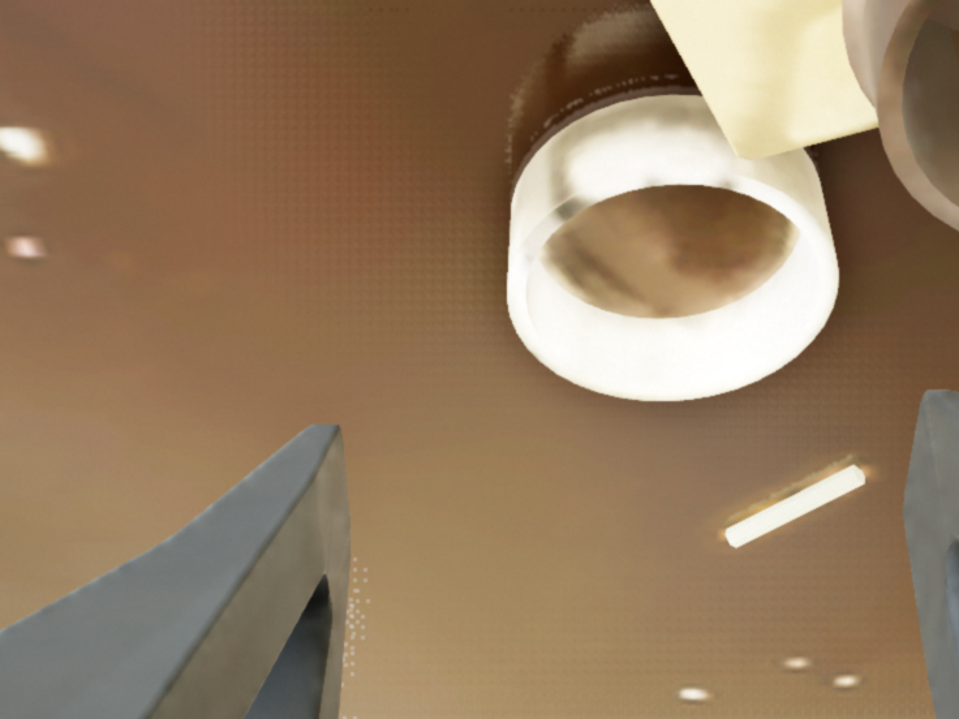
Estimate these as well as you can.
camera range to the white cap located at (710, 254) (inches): 7
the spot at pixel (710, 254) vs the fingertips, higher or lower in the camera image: higher
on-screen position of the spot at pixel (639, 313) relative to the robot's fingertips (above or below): above
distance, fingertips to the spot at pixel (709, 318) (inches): 2
